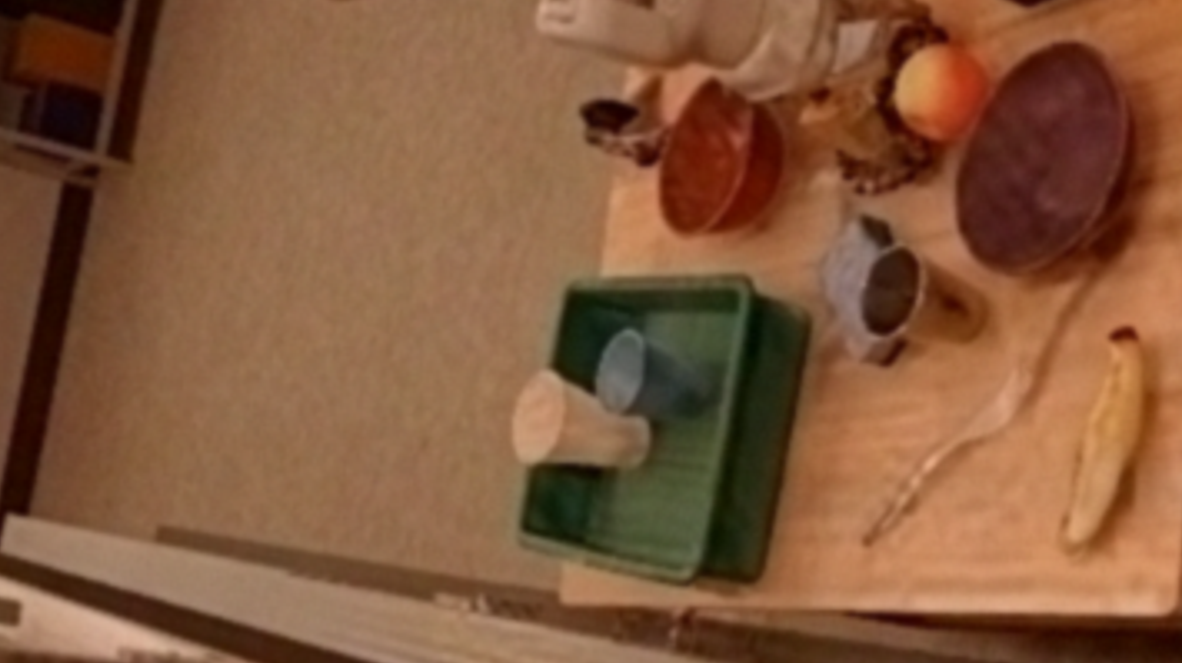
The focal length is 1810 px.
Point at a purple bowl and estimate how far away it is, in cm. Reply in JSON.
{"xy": [1023, 158], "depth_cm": 132.0}
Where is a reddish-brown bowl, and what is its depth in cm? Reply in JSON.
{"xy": [704, 188], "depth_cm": 167.6}
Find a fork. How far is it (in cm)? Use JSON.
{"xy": [1007, 398], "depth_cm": 129.8}
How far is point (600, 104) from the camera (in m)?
1.829
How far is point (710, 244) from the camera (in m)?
1.688
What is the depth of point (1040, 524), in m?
1.250
